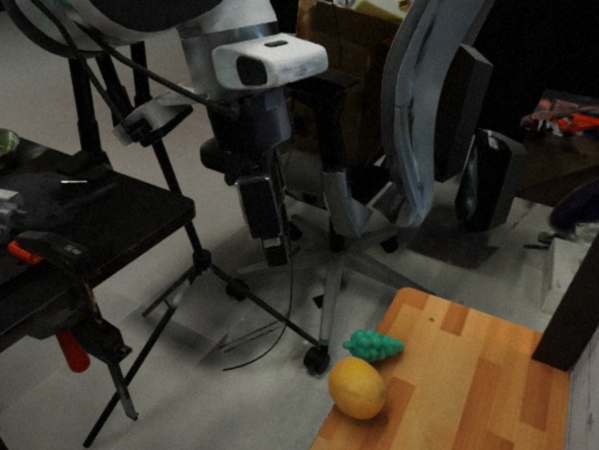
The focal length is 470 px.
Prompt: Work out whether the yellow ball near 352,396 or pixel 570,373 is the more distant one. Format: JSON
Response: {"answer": "pixel 570,373"}

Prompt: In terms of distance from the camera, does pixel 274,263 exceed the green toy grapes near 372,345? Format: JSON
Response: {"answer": false}

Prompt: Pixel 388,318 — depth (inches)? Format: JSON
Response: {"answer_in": 26.2}

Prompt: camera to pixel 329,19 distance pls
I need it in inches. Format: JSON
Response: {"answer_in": 40.4}

